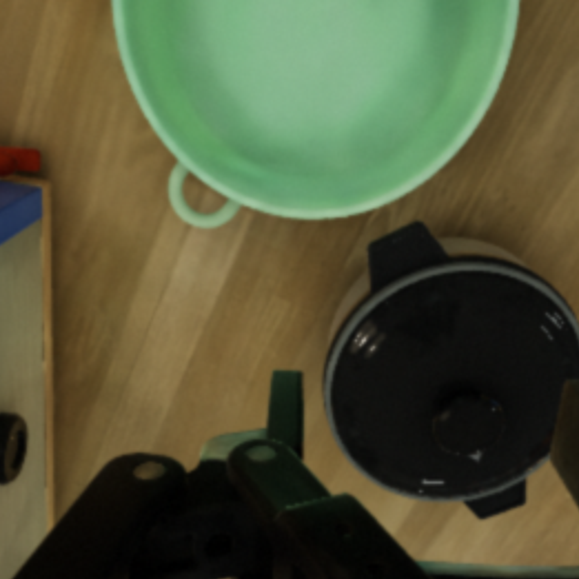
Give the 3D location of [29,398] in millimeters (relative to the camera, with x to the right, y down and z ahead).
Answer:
(-136, 59, 365)

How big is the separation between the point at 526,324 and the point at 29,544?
29.5 cm

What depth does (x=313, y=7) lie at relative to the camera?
0.338 meters

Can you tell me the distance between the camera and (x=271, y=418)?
0.136 metres

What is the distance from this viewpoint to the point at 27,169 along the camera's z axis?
35.7 cm

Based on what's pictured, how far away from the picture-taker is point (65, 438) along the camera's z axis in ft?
1.348

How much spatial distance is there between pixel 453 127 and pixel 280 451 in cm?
22.4

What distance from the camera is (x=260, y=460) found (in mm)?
116

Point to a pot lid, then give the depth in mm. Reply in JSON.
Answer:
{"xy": [451, 358], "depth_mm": 312}

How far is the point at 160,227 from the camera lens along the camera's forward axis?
1.220 feet

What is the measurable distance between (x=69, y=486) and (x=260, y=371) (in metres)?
0.143

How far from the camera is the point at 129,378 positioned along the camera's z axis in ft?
1.306

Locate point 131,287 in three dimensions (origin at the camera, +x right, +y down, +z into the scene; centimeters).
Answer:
(-8.4, 0.2, 38.2)

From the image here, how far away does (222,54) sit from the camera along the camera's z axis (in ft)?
1.129
